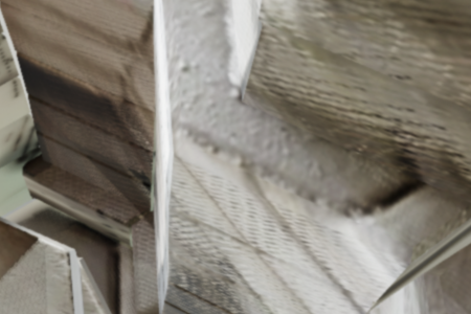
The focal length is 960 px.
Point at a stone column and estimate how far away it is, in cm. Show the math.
Position in the image: (279, 200)
Opposite edges: (159, 62), (423, 264)
Apparent size = sqrt((423 - 159)^2 + (264 - 62)^2) = 332 px
True size: about 15.0 cm
Distance = focal length * true size / apparent size = 960 * 15.0 / 332 = 43.4 cm
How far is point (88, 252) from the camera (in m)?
0.950
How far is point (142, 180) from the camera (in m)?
0.815
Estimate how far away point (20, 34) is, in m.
0.669
